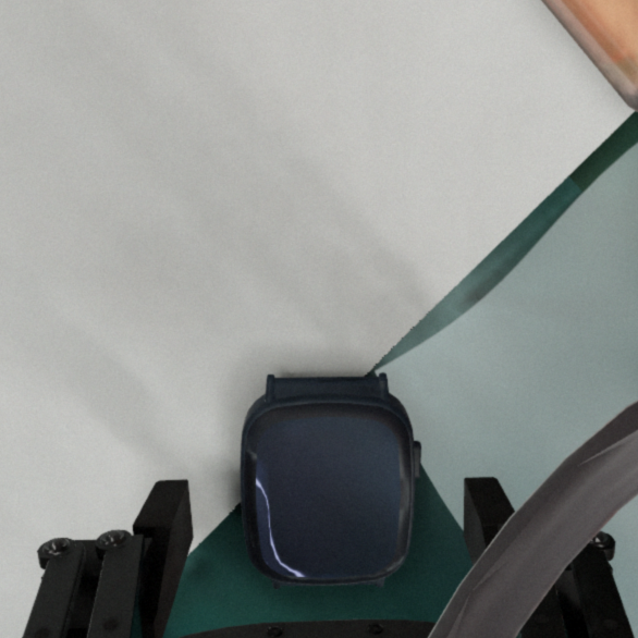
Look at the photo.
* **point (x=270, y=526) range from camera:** 17.5 centimetres
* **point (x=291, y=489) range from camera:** 17.2 centimetres
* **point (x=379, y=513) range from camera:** 17.5 centimetres
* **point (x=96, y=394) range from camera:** 18.2 centimetres
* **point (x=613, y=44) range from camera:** 14.1 centimetres
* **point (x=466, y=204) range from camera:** 16.8 centimetres
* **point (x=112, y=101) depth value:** 16.2 centimetres
